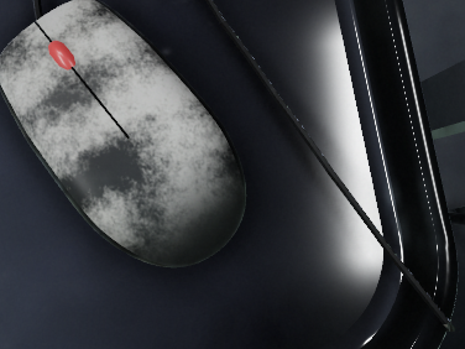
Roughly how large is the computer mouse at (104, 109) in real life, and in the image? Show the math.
Physical span: about 10.4 cm
Endpoints: (33, 21), (217, 251)
Apparent span = sqrt((217 - 33)^2 + (251 - 21)^2) = 295 px
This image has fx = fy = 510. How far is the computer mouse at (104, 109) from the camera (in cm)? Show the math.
Depth = focal length * physical span / apparent span = 510 * 10.4 / 295 = 18.0 cm
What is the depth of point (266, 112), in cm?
20.5
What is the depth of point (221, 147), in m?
0.170
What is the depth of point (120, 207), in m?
0.162
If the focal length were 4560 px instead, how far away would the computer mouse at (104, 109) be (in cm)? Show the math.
Depth = focal length * physical span / apparent span = 4560 * 10.4 / 295 = 160.8 cm
